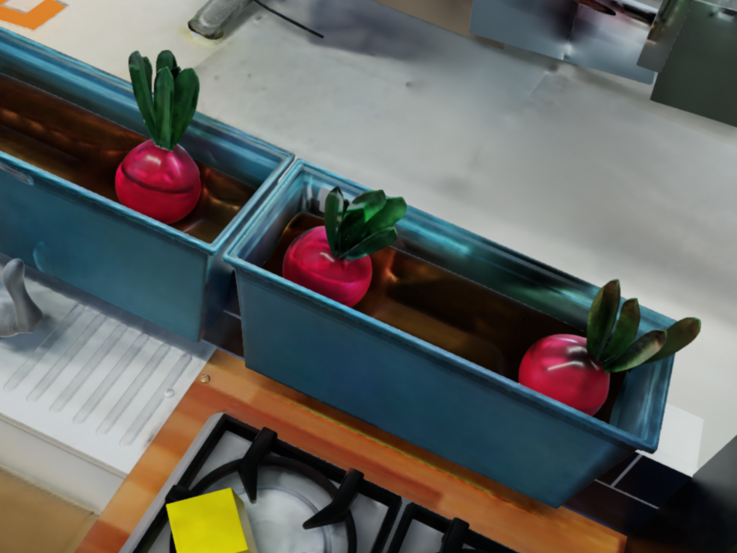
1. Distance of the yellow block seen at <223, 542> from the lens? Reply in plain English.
About 47.3 cm from the camera.
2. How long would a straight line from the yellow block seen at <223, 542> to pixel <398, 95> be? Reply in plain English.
Approximately 145.9 cm.
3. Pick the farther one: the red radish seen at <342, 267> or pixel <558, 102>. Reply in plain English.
I'd go with pixel <558, 102>.
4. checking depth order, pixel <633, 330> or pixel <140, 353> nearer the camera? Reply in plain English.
Looks like pixel <633, 330>.
